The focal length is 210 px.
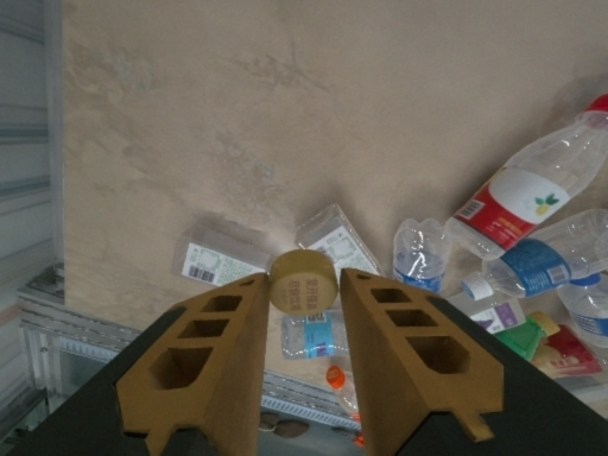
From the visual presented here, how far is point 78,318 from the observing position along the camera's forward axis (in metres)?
0.355

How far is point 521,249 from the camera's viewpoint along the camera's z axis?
0.240 meters

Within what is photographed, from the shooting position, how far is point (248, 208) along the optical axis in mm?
261

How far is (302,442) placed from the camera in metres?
0.535

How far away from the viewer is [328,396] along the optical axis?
17.42 inches

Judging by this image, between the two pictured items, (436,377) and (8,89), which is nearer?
(436,377)

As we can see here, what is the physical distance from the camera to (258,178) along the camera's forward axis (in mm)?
245

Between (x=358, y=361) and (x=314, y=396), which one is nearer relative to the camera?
(x=358, y=361)

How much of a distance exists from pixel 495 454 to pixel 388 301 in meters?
0.047

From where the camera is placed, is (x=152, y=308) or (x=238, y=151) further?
(x=152, y=308)

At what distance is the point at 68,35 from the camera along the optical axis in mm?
191

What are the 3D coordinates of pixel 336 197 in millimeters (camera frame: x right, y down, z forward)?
(40, -37, 253)

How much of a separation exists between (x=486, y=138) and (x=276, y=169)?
0.232 m

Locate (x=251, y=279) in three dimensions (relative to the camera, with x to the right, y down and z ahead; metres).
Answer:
(-0.021, 0.020, 0.081)

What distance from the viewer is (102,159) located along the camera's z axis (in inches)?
9.38

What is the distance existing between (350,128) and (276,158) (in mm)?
87

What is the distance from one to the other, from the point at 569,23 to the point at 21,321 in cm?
82.6
